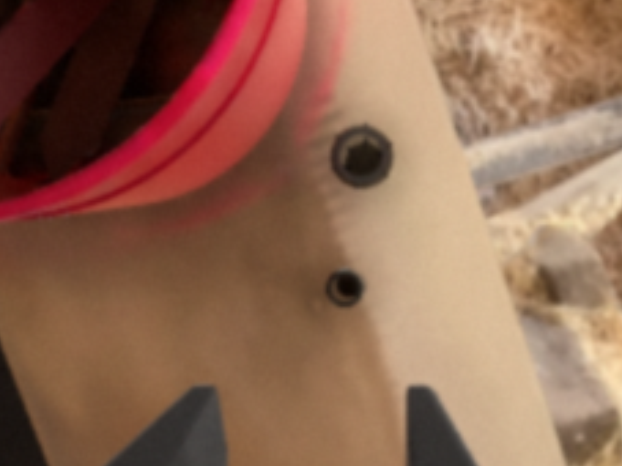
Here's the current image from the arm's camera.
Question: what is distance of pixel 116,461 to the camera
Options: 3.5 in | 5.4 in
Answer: 3.5 in

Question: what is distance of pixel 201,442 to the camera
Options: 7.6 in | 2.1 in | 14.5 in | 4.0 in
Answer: 4.0 in

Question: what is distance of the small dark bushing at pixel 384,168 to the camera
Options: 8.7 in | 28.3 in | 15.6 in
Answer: 8.7 in

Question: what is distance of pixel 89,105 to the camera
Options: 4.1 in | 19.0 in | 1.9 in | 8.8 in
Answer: 8.8 in

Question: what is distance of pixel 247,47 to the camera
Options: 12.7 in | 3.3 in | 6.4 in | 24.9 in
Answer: 6.4 in

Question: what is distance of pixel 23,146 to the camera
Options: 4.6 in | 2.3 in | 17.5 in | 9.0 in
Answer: 9.0 in

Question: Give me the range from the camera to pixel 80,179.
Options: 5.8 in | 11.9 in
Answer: 5.8 in

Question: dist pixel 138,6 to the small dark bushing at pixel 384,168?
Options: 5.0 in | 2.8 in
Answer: 2.8 in

